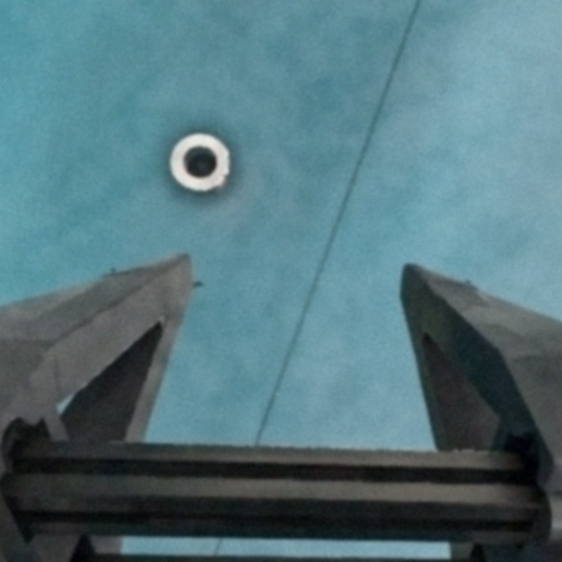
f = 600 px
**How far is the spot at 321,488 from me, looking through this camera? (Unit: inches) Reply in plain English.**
Estimated at 3.2 inches.

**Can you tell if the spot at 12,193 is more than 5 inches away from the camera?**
yes

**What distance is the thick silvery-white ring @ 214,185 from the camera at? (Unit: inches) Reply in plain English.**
Roughly 10.7 inches from the viewpoint.

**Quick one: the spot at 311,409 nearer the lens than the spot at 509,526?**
no

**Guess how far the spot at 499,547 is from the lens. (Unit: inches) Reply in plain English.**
Roughly 3.7 inches from the viewpoint.

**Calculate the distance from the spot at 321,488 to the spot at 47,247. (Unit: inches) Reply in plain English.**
About 9.0 inches.

